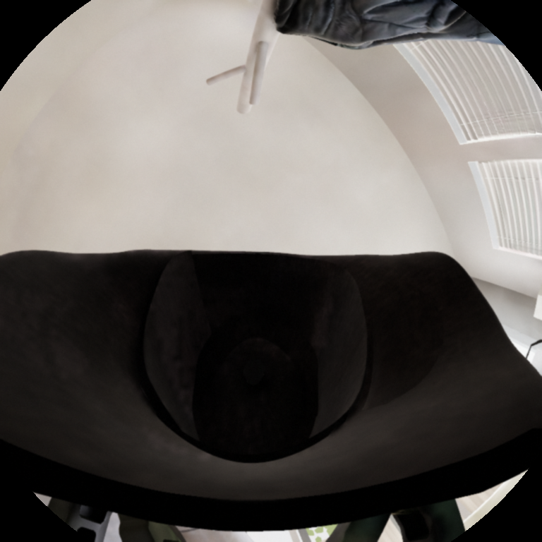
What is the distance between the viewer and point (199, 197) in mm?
1239

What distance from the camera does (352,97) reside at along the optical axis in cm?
130.0

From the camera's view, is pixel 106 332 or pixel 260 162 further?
pixel 260 162

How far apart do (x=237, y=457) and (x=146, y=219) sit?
1.408 metres

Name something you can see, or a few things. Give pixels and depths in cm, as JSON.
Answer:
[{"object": "black hat", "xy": [78, 358], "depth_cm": 3.5}, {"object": "white coat stand", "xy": [269, 32], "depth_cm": 19.2}]

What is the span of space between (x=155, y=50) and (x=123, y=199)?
115.2cm

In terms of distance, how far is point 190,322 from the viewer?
6.80 inches

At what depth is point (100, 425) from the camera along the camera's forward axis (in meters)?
0.017

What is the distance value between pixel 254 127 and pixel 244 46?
74.0 centimetres

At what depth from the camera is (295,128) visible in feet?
4.173

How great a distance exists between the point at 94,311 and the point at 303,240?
4.722 feet

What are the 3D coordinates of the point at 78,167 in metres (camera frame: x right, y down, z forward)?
(-1.255, -0.675, 0.968)

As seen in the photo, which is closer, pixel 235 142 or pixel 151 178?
pixel 151 178

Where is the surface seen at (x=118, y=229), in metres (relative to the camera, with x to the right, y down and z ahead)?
(-0.944, -0.260, 1.146)

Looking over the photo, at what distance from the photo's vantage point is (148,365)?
7.2 centimetres

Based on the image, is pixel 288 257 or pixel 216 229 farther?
pixel 216 229

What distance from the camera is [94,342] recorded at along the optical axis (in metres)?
0.051

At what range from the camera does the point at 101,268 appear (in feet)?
0.308
